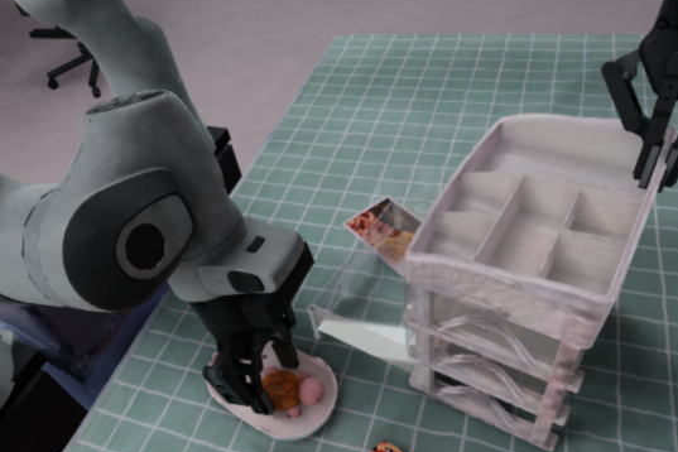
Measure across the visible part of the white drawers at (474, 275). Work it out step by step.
Real span ~ 30.8 cm
Opposite edges: (424, 393), (544, 113)
Apparent span = sqrt((544 - 424)**2 + (393 - 113)**2) = 305 px
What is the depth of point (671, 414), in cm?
51.7
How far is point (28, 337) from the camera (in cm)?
83.8
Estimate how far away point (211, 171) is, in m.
0.427
